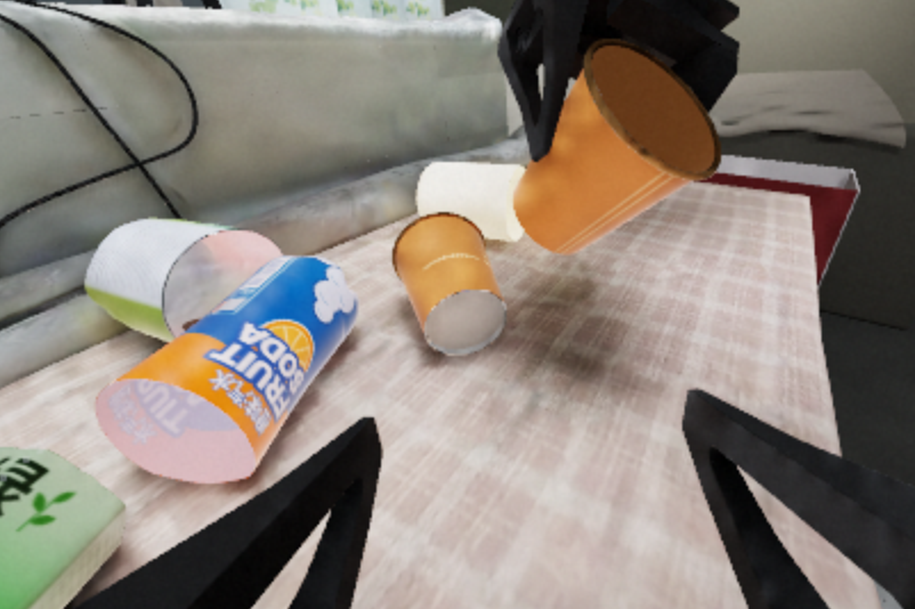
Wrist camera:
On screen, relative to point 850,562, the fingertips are higher.
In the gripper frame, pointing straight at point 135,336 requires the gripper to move down.
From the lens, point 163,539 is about 168 mm away.
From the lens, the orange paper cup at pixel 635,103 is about 209 mm away.
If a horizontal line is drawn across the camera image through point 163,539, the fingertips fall above it.
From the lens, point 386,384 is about 247 mm away.
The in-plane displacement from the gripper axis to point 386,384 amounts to 80 mm to the left and 80 mm down.
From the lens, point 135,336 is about 285 mm away.
